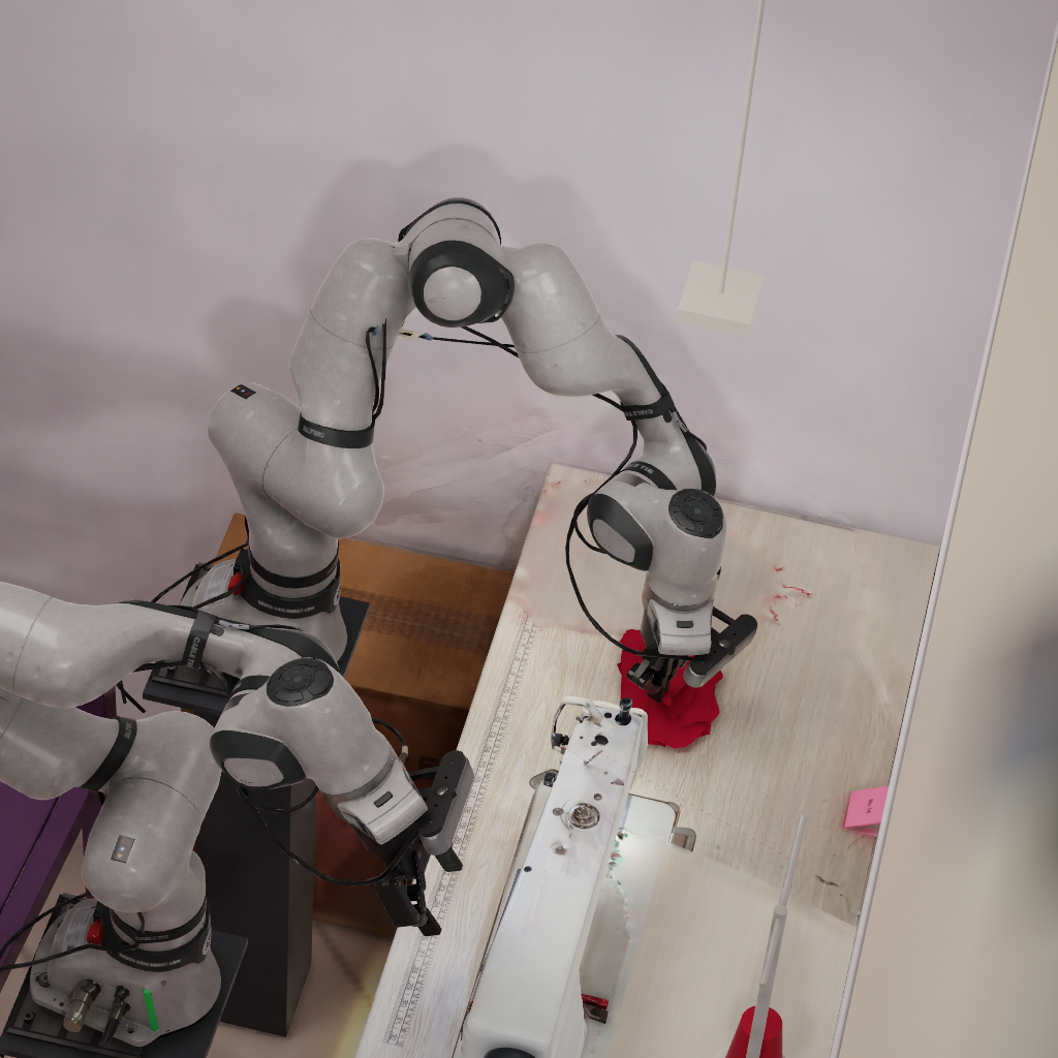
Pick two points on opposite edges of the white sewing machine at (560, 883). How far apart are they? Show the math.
Real size: about 17.8 cm
Edge pixels: (510, 868), (647, 909)
Apparent size = sqrt((647 - 510)^2 + (909 - 868)^2) = 143 px
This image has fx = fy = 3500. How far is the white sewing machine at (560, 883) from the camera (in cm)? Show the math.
Depth = focal length * real size / apparent size = 3500 * 17.8 / 143 = 435.7 cm
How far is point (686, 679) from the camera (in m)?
4.31
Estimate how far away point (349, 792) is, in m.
3.63
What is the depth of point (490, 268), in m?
4.08
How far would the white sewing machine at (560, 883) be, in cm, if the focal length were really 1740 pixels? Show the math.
Depth = focal length * real size / apparent size = 1740 * 17.8 / 143 = 216.6 cm
